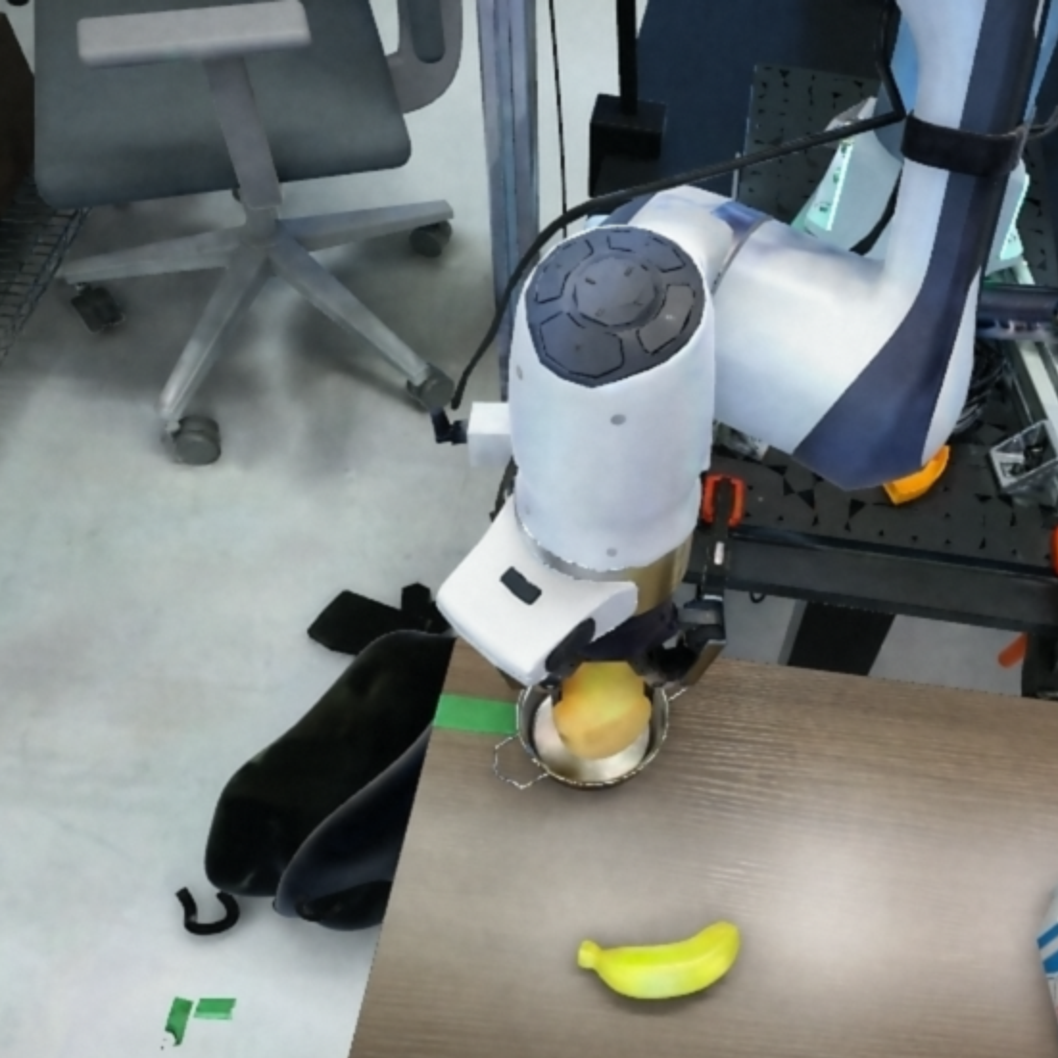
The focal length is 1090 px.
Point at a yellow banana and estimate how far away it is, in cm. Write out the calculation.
Pixel: (690, 966)
Edges: (598, 973), (736, 953)
Size in pixels = √((736 - 598)² + (973 - 953)²) = 139 px
Actual size ≈ 8.3 cm
Depth = focal length · actual size / size in pixels = 1090 · 8.3 / 139 = 65.1 cm
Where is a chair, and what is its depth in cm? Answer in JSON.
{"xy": [302, 98], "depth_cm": 144.7}
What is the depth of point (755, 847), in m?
0.70
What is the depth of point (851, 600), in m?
0.80
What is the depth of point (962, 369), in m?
0.47
